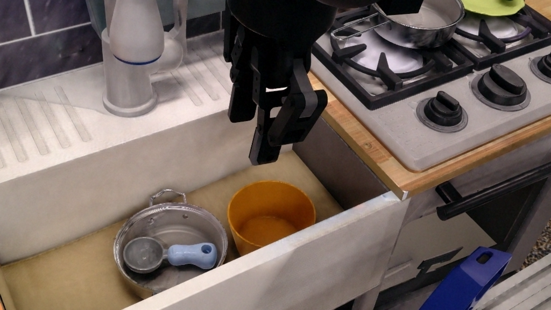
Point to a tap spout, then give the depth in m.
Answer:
[135, 22], 0.401 m

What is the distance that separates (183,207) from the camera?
0.60 m

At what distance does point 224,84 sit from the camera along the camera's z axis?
629 mm

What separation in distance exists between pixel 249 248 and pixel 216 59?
206mm

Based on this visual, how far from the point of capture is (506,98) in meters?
0.62

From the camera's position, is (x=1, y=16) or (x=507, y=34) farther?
(x=507, y=34)

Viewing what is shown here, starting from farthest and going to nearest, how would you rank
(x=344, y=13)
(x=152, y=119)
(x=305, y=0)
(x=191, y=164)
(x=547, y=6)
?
(x=547, y=6) → (x=344, y=13) → (x=191, y=164) → (x=152, y=119) → (x=305, y=0)

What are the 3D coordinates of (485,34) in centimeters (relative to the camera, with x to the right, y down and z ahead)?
(22.2, -12.7, 67.8)

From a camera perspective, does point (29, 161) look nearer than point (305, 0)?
No

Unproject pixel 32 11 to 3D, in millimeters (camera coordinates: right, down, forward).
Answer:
(-213, -125, 562)

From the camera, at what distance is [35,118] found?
1.883ft

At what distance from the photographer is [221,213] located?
25.10 inches

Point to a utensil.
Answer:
(149,257)

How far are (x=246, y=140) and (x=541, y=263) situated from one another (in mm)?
301

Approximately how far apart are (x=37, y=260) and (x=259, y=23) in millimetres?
331

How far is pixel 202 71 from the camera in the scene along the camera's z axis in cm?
64.2

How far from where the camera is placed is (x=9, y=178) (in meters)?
0.52

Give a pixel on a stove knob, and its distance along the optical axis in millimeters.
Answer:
(503,82), 621 millimeters

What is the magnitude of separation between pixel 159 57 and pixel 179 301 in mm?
178

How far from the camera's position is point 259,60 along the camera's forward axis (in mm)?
438
